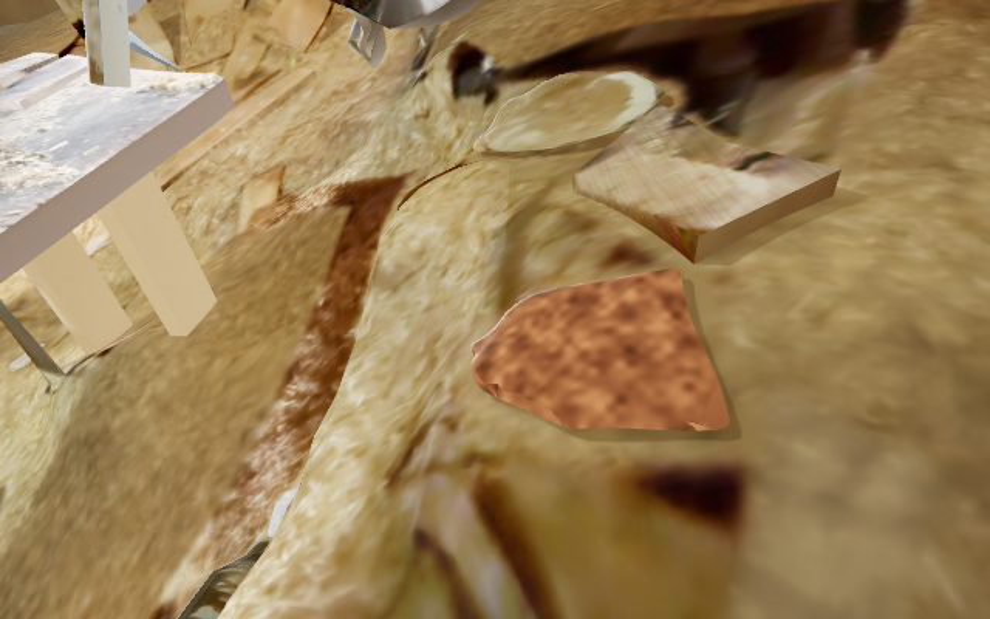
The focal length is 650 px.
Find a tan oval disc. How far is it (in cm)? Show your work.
Location: (624, 101)
Opposite edges: (484, 133), (655, 83)
Size in pixels = √((655 - 484)² + (133 - 83)²) = 178 px
True size ≈ 22.9 cm
Distance from the camera = focal length · true size / size in pixels = 650 · 22.9 / 178 = 83.6 cm
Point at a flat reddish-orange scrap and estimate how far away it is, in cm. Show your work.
Location: (560, 359)
Opposite edges: (479, 387), (703, 346)
Size in pixels = √((703 - 479)² + (387 - 346)²) = 228 px
True size ≈ 14.6 cm
Distance from the camera = focal length · true size / size in pixels = 650 · 14.6 / 228 = 41.6 cm
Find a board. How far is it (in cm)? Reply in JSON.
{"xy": [682, 180], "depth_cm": 53.4}
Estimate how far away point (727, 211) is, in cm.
46.7
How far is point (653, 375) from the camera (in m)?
0.395
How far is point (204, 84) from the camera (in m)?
0.953
